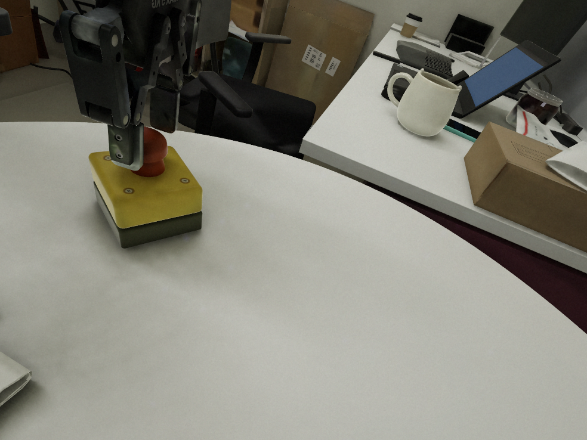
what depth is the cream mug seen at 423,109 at Roughly 65.8 centimetres.
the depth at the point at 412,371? Roughly 27.4 centimetres.
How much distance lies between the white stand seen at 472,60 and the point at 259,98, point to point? Roughly 112.6 centimetres.
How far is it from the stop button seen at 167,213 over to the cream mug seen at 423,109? Roughly 55.9 centimetres.
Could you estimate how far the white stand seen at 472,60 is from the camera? Roughly 166.3 centimetres.
